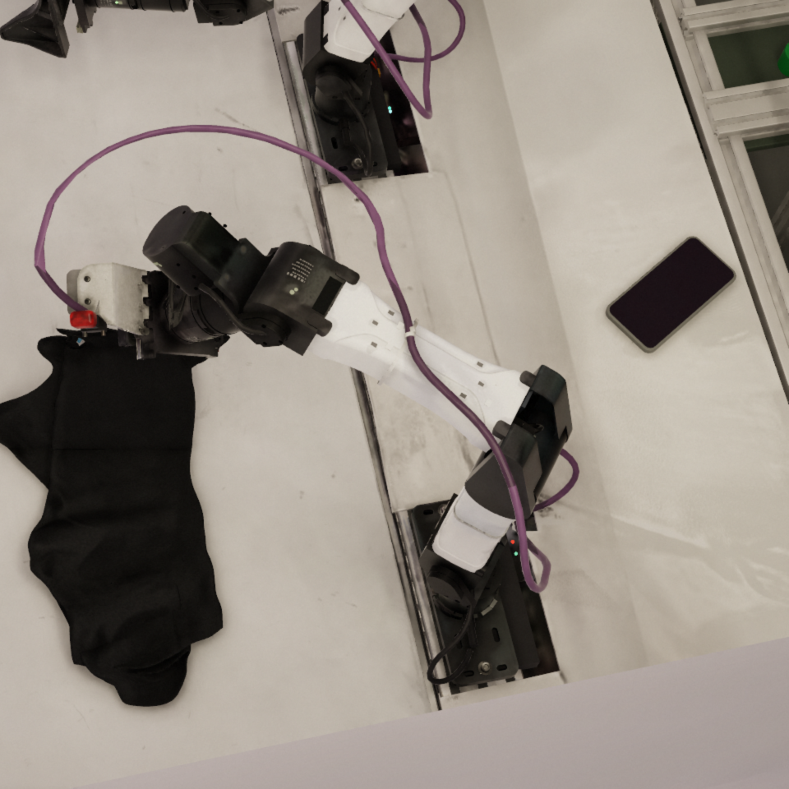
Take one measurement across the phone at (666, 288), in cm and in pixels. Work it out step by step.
Actual span ≈ 7.5 cm
Endpoints: (649, 269), (692, 318)
Span in the image = √((692 − 649)² + (318 − 269)²) = 65 px
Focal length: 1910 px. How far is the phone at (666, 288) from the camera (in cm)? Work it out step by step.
Depth = focal length × actual span ÷ span in the image = 1910 × 7.5 ÷ 65 = 220.4 cm
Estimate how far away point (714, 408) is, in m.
2.130
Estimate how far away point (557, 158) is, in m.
2.253
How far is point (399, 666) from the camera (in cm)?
200.3
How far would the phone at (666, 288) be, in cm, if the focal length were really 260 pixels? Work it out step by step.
Depth = focal length × actual span ÷ span in the image = 260 × 7.5 ÷ 65 = 30.0 cm
